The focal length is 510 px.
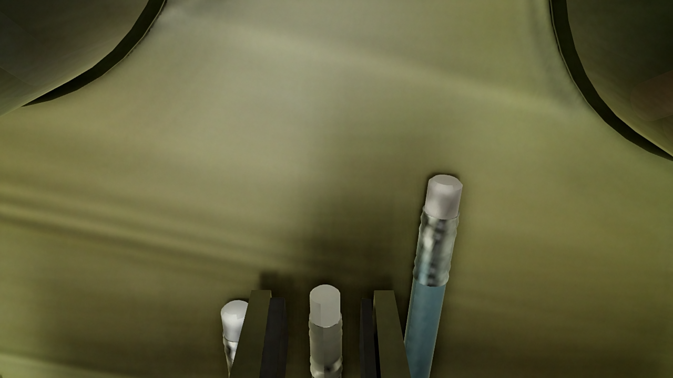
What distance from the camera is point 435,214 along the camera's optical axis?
0.10m

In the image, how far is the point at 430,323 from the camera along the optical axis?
0.11 meters

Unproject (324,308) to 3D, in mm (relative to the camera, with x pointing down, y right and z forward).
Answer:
(26, -3, 109)

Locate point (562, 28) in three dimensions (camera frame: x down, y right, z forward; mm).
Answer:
(-28, 39, 87)

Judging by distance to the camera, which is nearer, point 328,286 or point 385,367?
point 385,367

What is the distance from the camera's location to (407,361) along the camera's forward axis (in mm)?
93

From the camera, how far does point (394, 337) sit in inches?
3.81

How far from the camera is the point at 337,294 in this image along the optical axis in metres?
0.11

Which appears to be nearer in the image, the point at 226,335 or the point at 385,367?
the point at 385,367

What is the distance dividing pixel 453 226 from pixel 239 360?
0.05 metres

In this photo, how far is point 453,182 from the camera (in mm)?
98

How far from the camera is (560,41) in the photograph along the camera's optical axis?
89mm

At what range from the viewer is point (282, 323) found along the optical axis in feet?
0.33

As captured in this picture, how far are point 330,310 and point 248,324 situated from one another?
0.061 feet

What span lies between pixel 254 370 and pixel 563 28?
0.08 meters

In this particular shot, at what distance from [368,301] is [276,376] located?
2.4 cm
